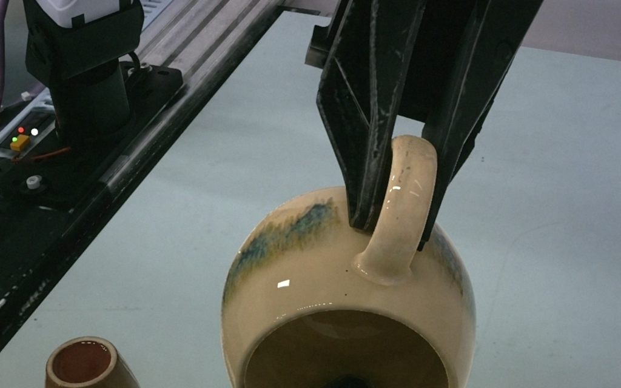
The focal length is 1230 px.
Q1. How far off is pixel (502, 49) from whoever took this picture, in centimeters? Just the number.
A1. 46.8

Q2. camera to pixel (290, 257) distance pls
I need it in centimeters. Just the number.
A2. 46.4

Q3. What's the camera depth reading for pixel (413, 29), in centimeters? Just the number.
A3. 46.3

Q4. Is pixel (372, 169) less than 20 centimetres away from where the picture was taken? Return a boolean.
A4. false

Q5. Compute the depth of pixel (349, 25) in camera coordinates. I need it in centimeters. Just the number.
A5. 49.1

